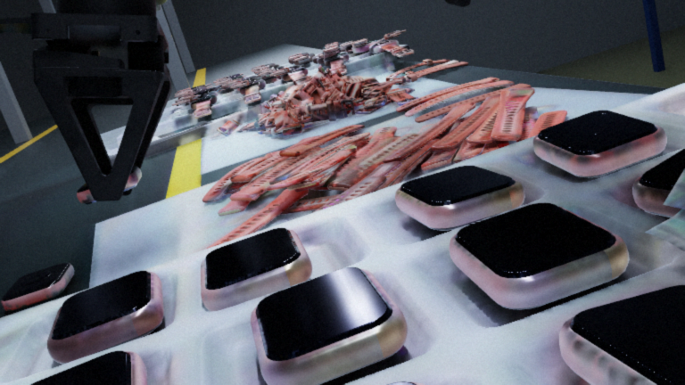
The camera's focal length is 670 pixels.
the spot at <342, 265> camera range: 23 cm
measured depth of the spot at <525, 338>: 15 cm
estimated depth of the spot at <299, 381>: 15 cm
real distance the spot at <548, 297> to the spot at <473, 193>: 7 cm
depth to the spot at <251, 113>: 87 cm
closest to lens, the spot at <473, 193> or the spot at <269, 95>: the spot at <473, 193>
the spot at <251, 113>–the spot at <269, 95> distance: 5 cm
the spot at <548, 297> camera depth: 16 cm
